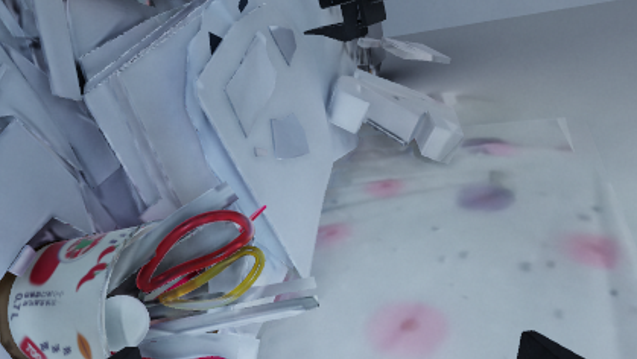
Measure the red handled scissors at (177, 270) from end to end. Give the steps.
Physical size ≈ 9.3 cm
Edge pixels: (136, 284), (252, 246)
Apparent size = √((252 − 136)² + (284 − 246)²) = 122 px
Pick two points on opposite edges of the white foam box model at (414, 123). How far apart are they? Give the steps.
Physical size ≈ 26.0 cm
Edge pixels: (332, 92), (461, 141)
Apparent size = √((461 − 332)² + (141 − 92)²) = 138 px
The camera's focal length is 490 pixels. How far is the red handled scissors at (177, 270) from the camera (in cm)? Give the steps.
Distance from the camera = focal length × physical size / apparent size = 490 × 9.3 / 122 = 37.4 cm
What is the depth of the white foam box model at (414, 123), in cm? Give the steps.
Distance from the camera = focal length × physical size / apparent size = 490 × 26.0 / 138 = 92.3 cm
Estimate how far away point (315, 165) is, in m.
0.77
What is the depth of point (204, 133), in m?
0.48
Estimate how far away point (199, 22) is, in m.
0.51
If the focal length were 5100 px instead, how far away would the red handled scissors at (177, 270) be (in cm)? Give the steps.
Distance from the camera = focal length × physical size / apparent size = 5100 × 9.3 / 122 = 388.8 cm
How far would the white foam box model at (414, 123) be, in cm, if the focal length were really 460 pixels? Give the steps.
Distance from the camera = focal length × physical size / apparent size = 460 × 26.0 / 138 = 86.7 cm
